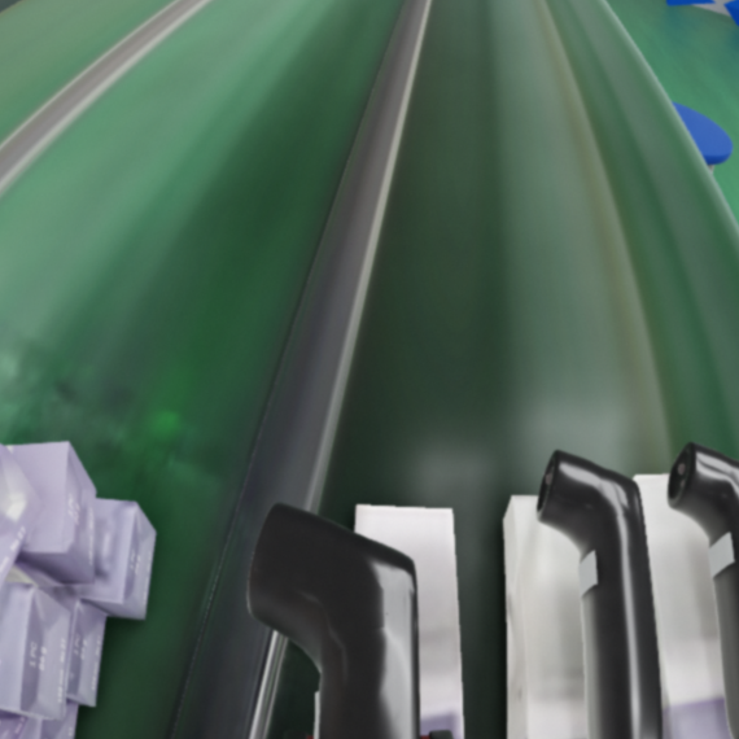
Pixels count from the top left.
**Question:** depth of the surface at (52, 507)
[millimetres]
**Answer:** 222

**Question:** Compare the depth of the surface at (148, 95) and the surface at (48, 385); which is closer to the camera?
**Answer:** surface at (48, 385)

**Question:** Under 200 mm from the camera, the surface at (197, 387)?
**Answer:** no

**Question:** Which is closer: the surface at (329, 160), the surface at (735, 670)?
**Answer:** surface at (735, 670)

**Question:** How far is the surface at (197, 387) away from the surface at (52, 507) (millimetres)?
**Answer:** 163

**Question:** Checking: how far is the surface at (43, 621) from my camera right now (millimetres)?
**Answer:** 206

**Question:** Work out how far the surface at (329, 160) is from the surface at (48, 385). [millimetres]
**Answer:** 329

